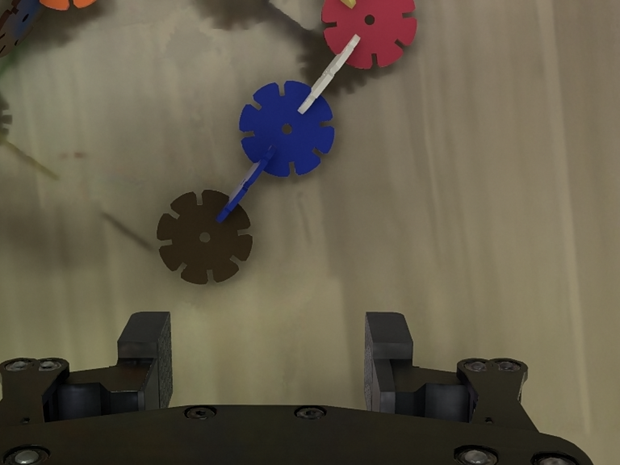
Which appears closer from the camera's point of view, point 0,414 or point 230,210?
point 0,414

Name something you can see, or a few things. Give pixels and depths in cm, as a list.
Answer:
- brown snowflake block (178, 229): 31.5 cm
- blue snowflake block (282, 110): 31.5 cm

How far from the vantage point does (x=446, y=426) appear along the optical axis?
13.4cm

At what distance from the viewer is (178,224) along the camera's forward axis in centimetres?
31.5

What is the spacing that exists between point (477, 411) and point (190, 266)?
18.3cm

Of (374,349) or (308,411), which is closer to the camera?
(308,411)

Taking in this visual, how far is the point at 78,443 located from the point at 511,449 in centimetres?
5.9

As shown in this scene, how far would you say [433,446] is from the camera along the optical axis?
0.128m

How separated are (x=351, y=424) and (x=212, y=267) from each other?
0.616 feet

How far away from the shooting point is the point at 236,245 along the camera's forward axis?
0.317m

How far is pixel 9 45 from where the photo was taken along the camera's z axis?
1.017ft

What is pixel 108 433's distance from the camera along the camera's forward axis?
0.429 feet

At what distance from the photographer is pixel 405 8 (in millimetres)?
316

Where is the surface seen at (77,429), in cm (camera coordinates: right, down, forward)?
(-3.3, 2.8, 13.2)

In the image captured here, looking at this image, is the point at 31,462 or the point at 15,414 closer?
the point at 31,462

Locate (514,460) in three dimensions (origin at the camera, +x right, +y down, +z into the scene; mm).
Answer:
(27, 30, 124)

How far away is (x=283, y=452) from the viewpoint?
0.126m
